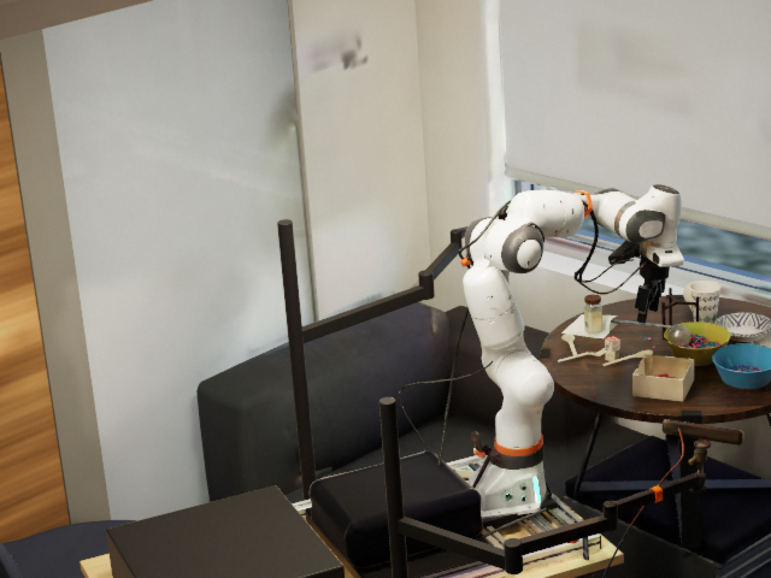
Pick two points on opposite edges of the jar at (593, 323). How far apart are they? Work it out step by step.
Physical size: about 8.7 cm
Edges: (593, 304), (593, 334)
Apparent size = 334 - 304 = 30 px
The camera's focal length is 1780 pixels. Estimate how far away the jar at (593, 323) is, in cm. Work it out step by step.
Distance = focal length * physical size / apparent size = 1780 * 8.7 / 30 = 516.2 cm
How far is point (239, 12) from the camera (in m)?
5.457
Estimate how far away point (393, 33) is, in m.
5.997
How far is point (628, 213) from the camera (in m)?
4.287
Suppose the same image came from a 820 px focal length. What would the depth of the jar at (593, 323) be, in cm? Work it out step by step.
Distance = focal length * physical size / apparent size = 820 * 8.7 / 30 = 237.8 cm
